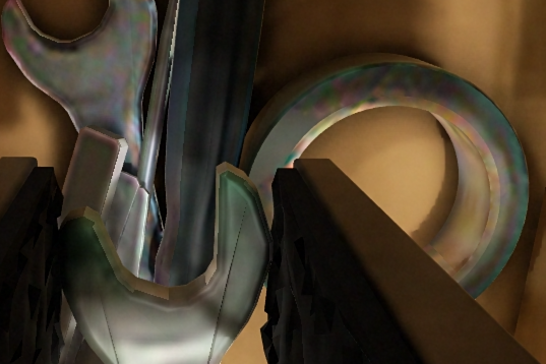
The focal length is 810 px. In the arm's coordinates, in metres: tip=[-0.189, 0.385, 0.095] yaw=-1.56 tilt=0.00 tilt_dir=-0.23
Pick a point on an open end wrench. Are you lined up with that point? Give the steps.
Open end wrench: at (112, 103)
Going straight down, the gripper lands at: (164, 134)
Gap right in the image ≈ -0.009 m
Gap up in the image ≈ 0.006 m
Image right, in the arm's axes = (cos(yaw), sin(yaw)) = (cos(-1.56), sin(-1.56)) = (0.011, -1.000)
Image up, in the arm's axes = (-sin(yaw), cos(yaw)) = (1.000, 0.011)
Move = gap right × image right + gap up × image up = -0.009 × (0.011, -1.000) + 0.006 × (1.000, 0.011) = (0.006, 0.009) m
Target = tip + move = (-0.189, 0.385) + (0.006, 0.009) = (-0.183, 0.394) m
Length of the move = √(0.006² + 0.009²) = 0.011 m
Lined up (within 0.02 m)? 0.011 < 0.02, so yes
